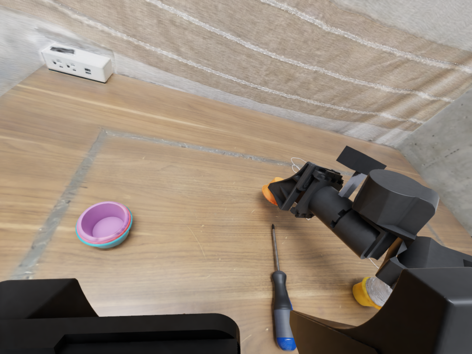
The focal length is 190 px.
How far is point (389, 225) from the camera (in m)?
0.222
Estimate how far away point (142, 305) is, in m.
0.280
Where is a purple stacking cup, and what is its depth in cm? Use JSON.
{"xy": [101, 228], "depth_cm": 31.1}
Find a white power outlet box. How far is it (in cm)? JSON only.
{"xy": [79, 63], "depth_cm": 50.3}
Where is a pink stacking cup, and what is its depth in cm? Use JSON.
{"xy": [111, 240], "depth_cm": 27.5}
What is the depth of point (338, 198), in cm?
29.2
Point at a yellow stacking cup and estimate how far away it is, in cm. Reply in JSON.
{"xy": [361, 296], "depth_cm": 37.9}
